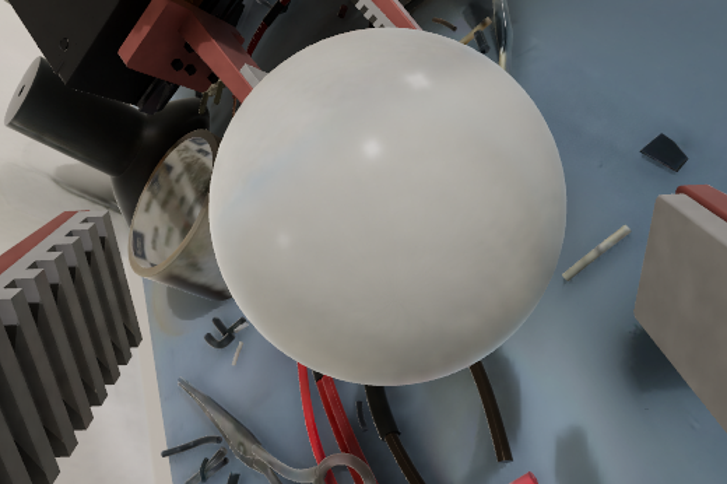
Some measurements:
how far left-right is the red wire at 306,403 relative to the hand
Report lengths in centimetres. 2.6 cm left
how far left-right is the spot at 161,223 relative to the hand
Report lengths in centimetres. 12.4 cm left
how far left-right is the metal scissors at 248,445 relative to the hand
Report lengths in centimetres. 5.3 cm left
how far left-right is the cream offcut at 579,267 relative to the hand
Report lengths in centimetres. 6.5 cm right
